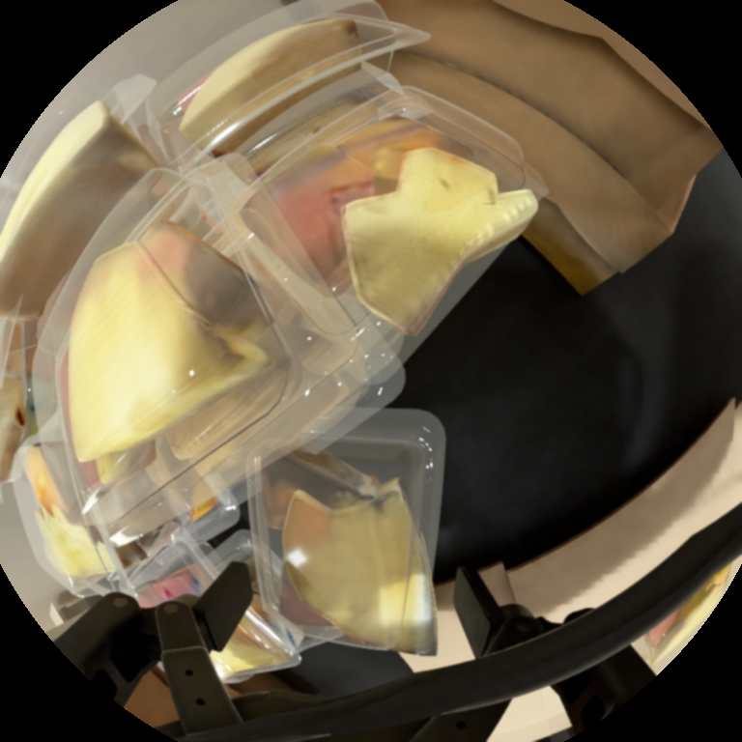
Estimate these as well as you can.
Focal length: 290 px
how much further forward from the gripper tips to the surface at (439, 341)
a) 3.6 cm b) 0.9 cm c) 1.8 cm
a
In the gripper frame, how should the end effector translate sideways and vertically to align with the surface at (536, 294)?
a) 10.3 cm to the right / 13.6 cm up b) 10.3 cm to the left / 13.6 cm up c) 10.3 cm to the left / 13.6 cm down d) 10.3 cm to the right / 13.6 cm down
a
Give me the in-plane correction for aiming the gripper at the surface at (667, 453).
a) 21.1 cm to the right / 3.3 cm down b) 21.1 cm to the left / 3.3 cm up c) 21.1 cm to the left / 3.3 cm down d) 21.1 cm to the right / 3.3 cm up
d
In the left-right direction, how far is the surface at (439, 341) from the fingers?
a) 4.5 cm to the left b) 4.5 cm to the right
b
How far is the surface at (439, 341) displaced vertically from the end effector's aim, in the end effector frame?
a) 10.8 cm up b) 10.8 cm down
a
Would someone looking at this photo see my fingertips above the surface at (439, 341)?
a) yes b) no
b
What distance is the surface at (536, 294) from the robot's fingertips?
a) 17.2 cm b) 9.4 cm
a
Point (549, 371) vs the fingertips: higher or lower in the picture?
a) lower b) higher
b
